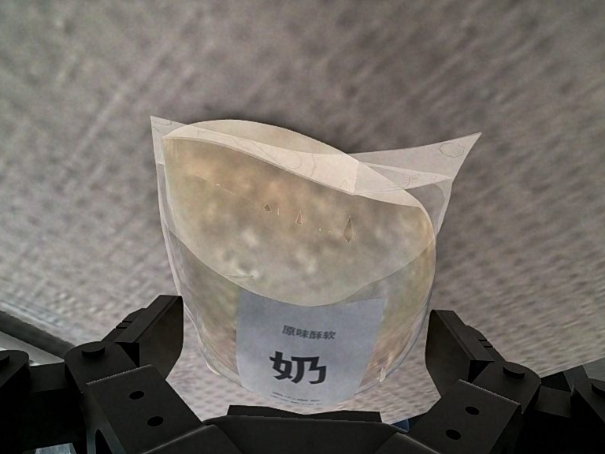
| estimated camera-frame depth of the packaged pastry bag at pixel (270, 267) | 116 mm |
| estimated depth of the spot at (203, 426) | 69 mm |
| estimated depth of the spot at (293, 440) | 76 mm |
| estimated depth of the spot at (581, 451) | 92 mm |
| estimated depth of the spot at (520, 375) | 97 mm |
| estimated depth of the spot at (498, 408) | 77 mm |
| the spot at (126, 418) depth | 71 mm |
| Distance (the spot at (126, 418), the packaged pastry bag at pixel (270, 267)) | 54 mm |
